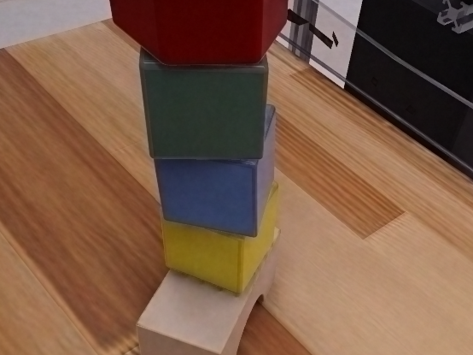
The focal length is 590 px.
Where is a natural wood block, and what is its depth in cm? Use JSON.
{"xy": [188, 322], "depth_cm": 19.2}
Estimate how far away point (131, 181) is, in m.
0.274
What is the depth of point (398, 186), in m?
0.297
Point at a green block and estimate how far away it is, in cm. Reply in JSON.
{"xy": [230, 109], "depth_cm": 14.5}
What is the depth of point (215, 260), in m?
0.192
